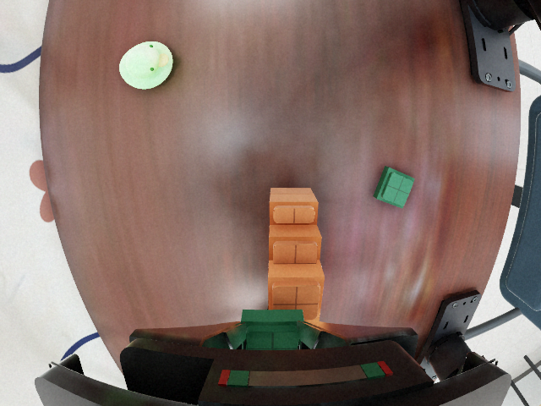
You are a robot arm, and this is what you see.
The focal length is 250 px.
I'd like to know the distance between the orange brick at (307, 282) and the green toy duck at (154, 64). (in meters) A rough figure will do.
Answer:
approx. 0.19 meters
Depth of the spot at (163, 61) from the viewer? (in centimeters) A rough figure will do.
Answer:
approx. 16 centimeters
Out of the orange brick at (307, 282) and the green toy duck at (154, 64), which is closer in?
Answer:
the orange brick
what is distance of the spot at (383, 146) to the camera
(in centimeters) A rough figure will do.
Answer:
approx. 21 centimeters
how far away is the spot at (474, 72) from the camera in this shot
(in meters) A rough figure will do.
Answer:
approx. 0.17 meters
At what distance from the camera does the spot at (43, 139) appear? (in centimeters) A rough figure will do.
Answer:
approx. 21 centimeters
